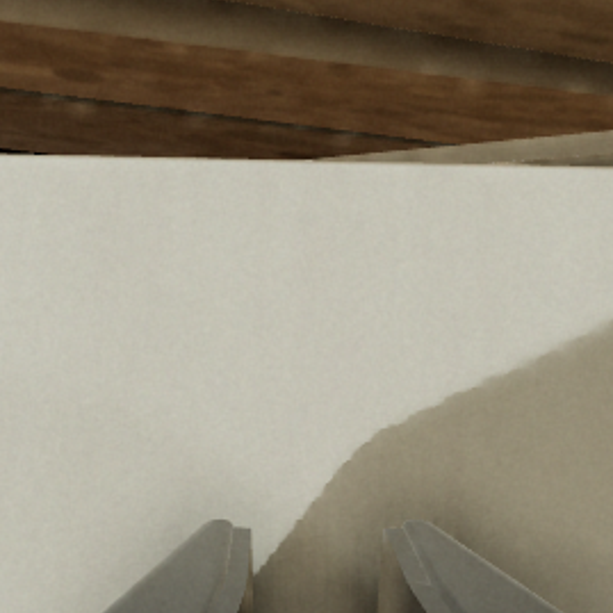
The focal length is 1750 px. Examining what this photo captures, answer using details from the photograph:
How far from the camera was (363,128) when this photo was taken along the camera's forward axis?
0.730 ft

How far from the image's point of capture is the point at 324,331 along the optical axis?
113 millimetres

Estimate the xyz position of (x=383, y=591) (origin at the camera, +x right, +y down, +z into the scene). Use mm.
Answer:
(4, 16, 99)

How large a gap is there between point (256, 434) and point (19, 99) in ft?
0.41

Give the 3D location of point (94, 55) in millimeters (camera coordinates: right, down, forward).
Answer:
(-26, -30, 212)

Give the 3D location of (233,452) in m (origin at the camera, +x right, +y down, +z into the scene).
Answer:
(-0.005, 0.009, 0.111)

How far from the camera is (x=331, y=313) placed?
11.3 centimetres

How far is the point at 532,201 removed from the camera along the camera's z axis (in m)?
0.12

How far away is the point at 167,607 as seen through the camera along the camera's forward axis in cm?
7.3

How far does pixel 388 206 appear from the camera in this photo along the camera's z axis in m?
0.12

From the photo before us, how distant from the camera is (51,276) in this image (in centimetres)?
11.4

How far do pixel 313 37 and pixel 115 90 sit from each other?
2.9 cm

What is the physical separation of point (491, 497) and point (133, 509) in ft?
0.07

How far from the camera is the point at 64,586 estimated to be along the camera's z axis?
10.8 cm

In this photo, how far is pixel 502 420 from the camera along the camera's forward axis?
0.11 m
